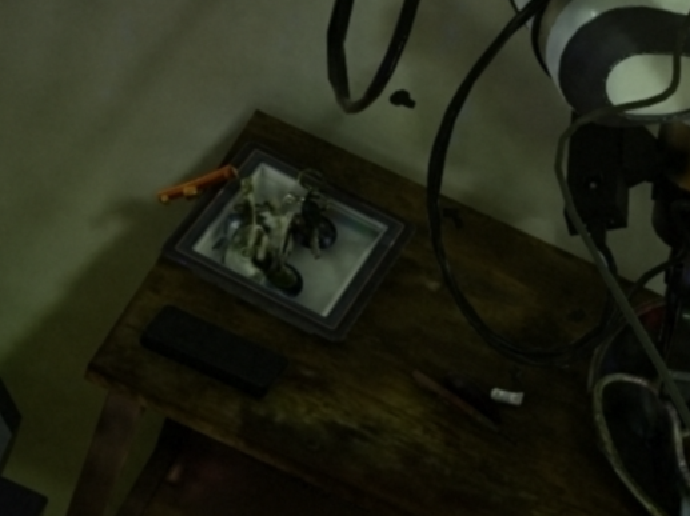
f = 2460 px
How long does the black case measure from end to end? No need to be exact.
0.1 metres
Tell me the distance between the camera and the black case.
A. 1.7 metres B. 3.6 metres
A
